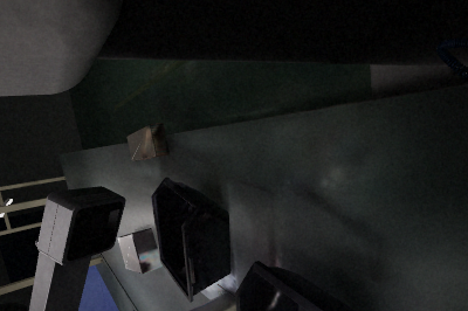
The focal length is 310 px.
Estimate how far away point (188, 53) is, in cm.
22.9
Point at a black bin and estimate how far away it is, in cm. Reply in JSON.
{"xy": [187, 258], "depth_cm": 41.1}
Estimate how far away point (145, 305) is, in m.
1.20
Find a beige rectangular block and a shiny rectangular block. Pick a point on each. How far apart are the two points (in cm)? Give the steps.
Beige rectangular block: at (157, 145), depth ≈ 58.2 cm
Shiny rectangular block: at (142, 254), depth ≈ 80.4 cm
Difference in the image plane ≈ 28.1 cm
Depth difference = 80.4 - 58.2 = 22.2 cm
Total distance = sqrt(difference in the image plane^2 + depth difference^2) = sqrt(28.1^2 + 22.2^2) = 35.8 cm
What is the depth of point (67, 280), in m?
0.22
